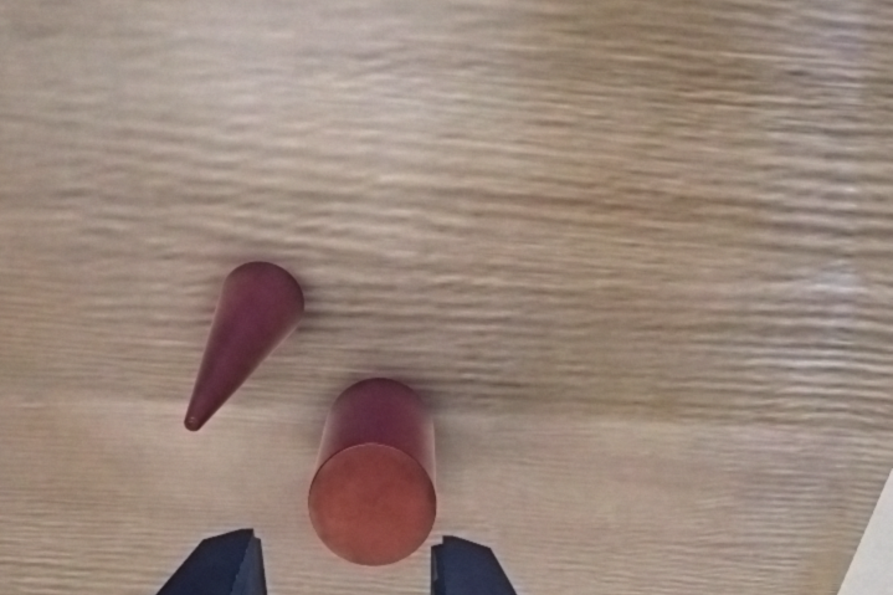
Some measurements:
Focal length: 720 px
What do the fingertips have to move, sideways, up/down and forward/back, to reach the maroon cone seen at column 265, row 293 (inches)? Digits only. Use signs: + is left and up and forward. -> (+1.0, +1.6, +2.6)
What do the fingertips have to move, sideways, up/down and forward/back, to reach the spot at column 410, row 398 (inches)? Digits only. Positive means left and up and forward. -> (-0.5, +0.1, +3.0)
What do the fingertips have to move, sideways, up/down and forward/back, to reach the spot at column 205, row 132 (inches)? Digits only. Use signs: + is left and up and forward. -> (+1.7, +3.1, +3.3)
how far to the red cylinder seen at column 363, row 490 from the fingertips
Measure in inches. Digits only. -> 1.7
